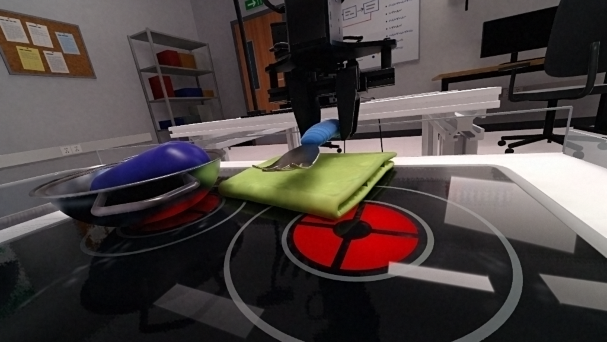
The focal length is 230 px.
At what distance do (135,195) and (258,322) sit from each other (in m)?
0.08

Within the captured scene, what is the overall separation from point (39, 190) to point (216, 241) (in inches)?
3.68

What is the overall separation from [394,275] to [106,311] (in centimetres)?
9.0

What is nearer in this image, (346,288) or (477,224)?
(346,288)

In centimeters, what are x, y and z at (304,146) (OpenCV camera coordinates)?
(0.1, -1.5, 14.4)

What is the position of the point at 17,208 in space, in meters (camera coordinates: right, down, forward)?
(-0.401, 0.052, 0.318)

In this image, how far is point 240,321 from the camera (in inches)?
2.42

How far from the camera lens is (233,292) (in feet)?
0.24

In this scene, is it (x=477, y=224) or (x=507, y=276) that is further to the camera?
(x=477, y=224)

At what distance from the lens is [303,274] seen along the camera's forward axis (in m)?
0.08

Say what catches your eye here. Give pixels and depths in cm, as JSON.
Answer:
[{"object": "green cloth", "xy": [341, 184], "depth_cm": 12.1}, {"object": "silver pot", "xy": [114, 203], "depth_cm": 10.1}]

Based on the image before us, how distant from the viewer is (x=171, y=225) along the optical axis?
4.94 inches

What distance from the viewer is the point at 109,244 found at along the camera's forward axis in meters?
0.11

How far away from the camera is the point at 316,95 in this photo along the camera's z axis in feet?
0.58

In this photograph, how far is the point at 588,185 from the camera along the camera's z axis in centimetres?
11.8

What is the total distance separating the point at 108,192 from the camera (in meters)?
0.10

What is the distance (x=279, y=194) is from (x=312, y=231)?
0.110ft

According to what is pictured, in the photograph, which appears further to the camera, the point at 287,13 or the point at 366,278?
the point at 287,13
